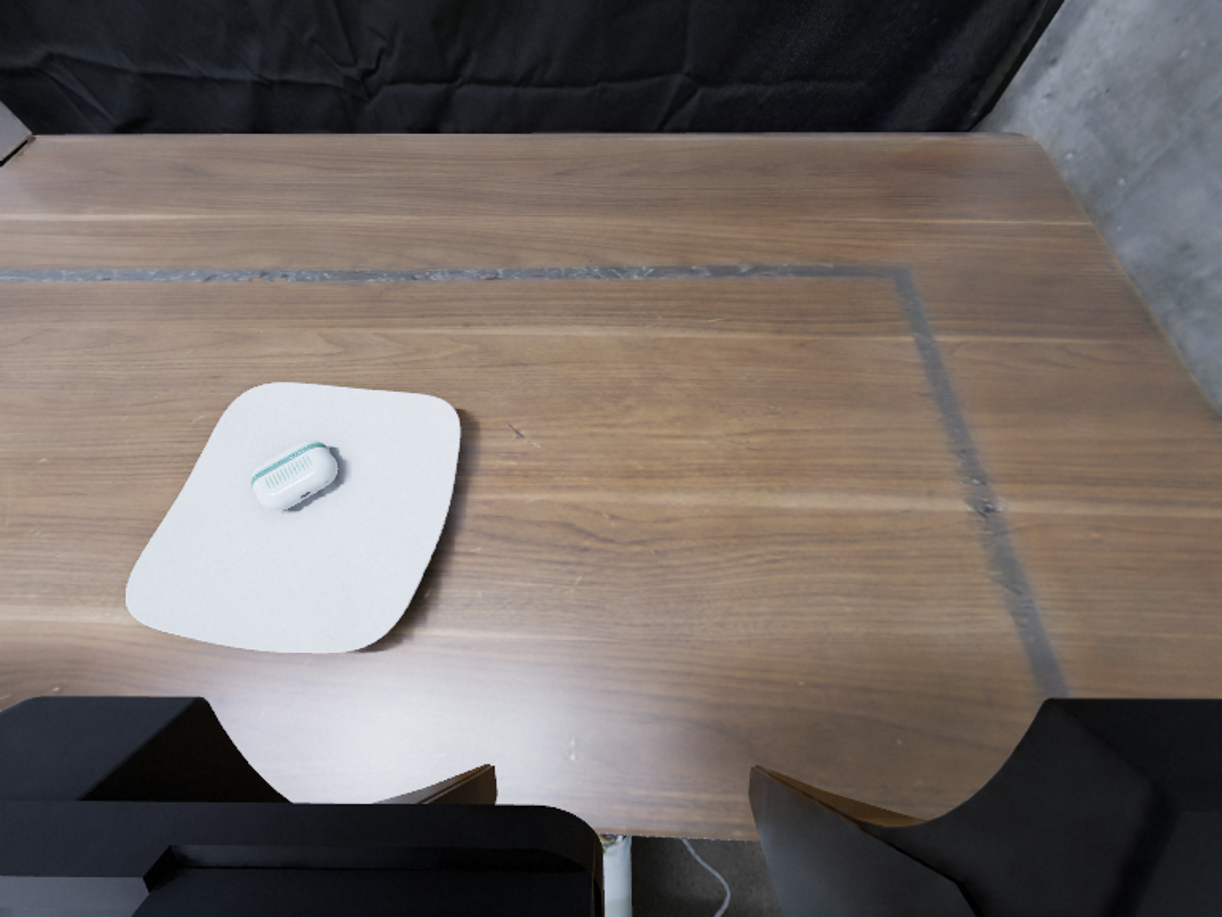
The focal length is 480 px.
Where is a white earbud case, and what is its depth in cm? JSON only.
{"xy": [285, 476], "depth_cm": 37.3}
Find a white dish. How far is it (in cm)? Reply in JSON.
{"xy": [244, 588], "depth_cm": 35.1}
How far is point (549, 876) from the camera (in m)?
0.032
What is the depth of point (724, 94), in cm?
60.7
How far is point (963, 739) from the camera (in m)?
0.309
